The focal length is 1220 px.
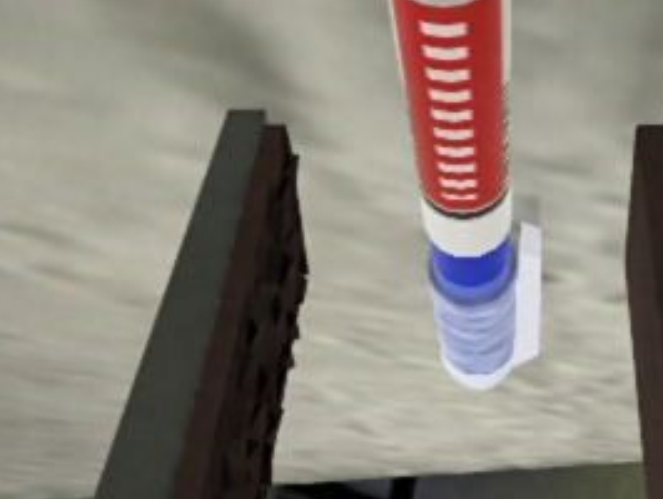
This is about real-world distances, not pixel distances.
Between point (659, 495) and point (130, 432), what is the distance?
4.0cm

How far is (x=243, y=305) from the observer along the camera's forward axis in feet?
0.33

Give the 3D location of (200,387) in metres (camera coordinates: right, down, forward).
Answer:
(-0.009, 0.010, 0.094)

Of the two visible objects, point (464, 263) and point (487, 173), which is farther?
point (464, 263)

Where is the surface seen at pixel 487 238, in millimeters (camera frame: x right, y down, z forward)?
(17, -1, 133)

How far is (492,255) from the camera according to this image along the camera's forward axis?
0.456 ft

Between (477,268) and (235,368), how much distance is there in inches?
1.97

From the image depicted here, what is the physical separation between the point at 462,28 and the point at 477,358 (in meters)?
0.08

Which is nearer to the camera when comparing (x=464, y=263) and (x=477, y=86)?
(x=477, y=86)

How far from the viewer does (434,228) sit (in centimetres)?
13.3

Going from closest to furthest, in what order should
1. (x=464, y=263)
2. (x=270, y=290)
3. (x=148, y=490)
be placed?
(x=148, y=490) < (x=270, y=290) < (x=464, y=263)

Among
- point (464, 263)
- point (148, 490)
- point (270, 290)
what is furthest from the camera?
point (464, 263)

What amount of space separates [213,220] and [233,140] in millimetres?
10

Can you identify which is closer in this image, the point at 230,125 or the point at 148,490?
the point at 148,490

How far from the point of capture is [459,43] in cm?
9.5

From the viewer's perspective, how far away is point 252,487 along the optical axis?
0.340ft

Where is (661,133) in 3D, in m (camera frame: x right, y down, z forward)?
(0.030, -0.010, 0.109)

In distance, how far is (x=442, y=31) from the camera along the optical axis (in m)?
0.09

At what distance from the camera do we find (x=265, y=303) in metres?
0.11

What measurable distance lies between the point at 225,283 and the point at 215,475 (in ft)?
0.06

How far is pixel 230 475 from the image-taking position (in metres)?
0.09

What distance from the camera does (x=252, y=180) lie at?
0.11 meters
